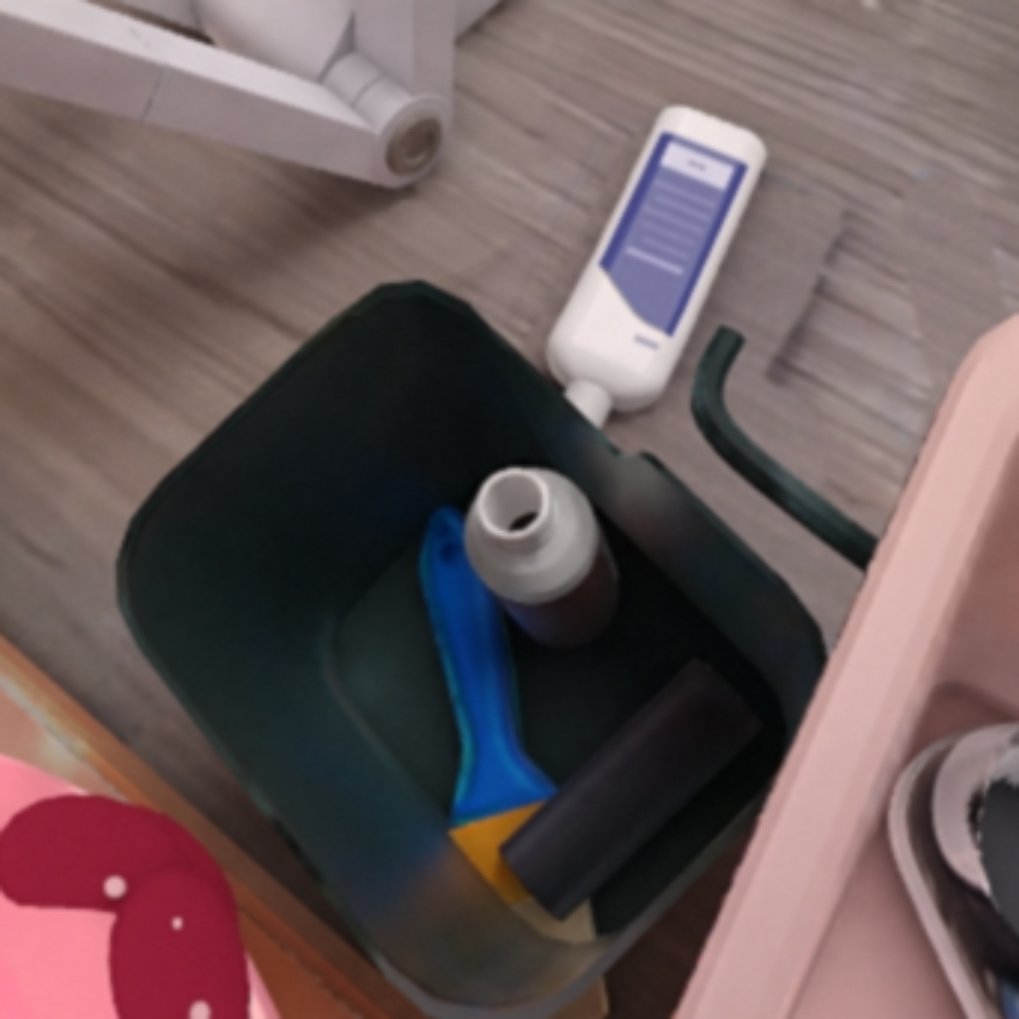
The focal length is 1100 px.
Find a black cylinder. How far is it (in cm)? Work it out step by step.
Pixel: (570, 823)
Edges: (527, 887), (732, 690)
Size in the image = √((732 − 527)² + (887 − 690)²) = 284 px
Real size ≈ 8.7 cm
Distance = focal length × real size / size in the image = 1100 × 8.7 / 284 = 33.7 cm
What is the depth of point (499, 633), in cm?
38.3
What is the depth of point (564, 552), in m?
0.31
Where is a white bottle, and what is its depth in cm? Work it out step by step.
Pixel: (630, 320)
Edges: (602, 232), (710, 285)
Size in the image = √((710 − 602)² + (285 − 232)²) = 120 px
Real size ≈ 4.6 cm
Distance = focal length × real size / size in the image = 1100 × 4.6 / 120 = 42.2 cm
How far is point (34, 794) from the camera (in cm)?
26.1
